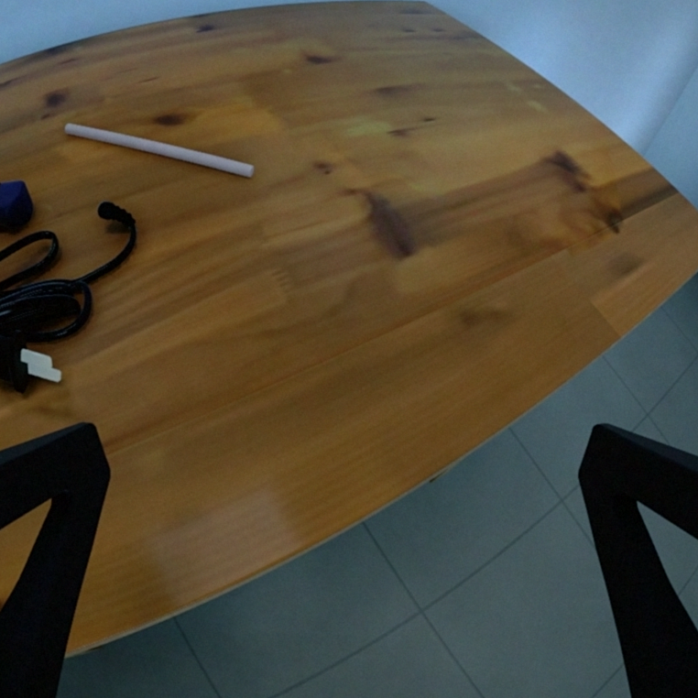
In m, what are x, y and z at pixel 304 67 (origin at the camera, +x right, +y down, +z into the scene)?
(-0.039, -0.243, 0.359)

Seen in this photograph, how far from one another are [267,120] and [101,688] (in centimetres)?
92.3

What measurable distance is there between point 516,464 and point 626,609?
0.994m

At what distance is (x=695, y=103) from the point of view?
3.951ft

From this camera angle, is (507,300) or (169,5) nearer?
(507,300)

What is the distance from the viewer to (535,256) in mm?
277

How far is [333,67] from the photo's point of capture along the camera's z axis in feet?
1.200

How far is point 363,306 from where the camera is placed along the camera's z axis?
0.235 metres

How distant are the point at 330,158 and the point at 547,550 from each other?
92.4 cm

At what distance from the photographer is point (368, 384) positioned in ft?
0.700

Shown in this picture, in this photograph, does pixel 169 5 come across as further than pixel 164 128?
Yes

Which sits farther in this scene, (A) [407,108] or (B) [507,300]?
(A) [407,108]

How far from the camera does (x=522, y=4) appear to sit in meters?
0.608

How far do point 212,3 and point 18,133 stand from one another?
273 millimetres

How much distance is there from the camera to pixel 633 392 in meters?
1.137

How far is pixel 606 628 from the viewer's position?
0.804 meters

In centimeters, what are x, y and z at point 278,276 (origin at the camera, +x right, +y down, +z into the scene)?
(-3.6, -3.7, 23.6)
